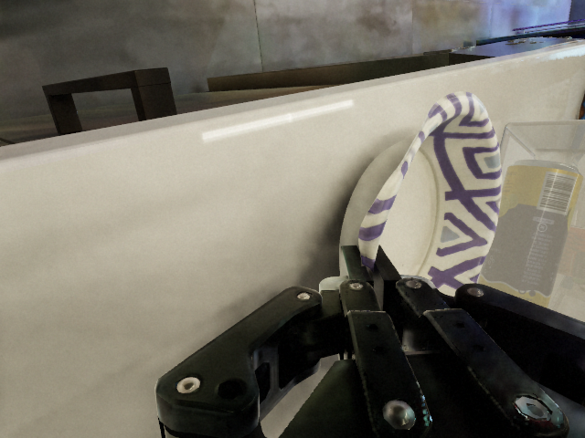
[request] Estimate depth: the spot at pixel (x=310, y=213). Measure in cm. Just the number.
[reply] 17.9
[request] Please report the distance between the lens and the spot at pixel (x=81, y=192). Measure in cm. Just the number.
[reply] 10.8
[request] Give me the range from the camera to the spot at pixel (x=492, y=166). Measure in cm. Just the number.
[reply] 22.6
[request] Going by depth from the camera, is the spot at pixel (x=239, y=45) the nearer one relative to the spot at pixel (x=228, y=245)?
[reply] No.
[request] Say the depth of the spot at pixel (x=532, y=365). Measure in cm. Just the number.
[reply] 10.8
[request] how far is the spot at pixel (x=81, y=192) from the spot at pixel (x=310, y=213) in real life
Measure in cm. Just the number.
[reply] 9.9
[request] Tell me how far into the scene the spot at pixel (x=173, y=87) sits, measured from the camera. Measure in cm. Just the number.
[reply] 99.8
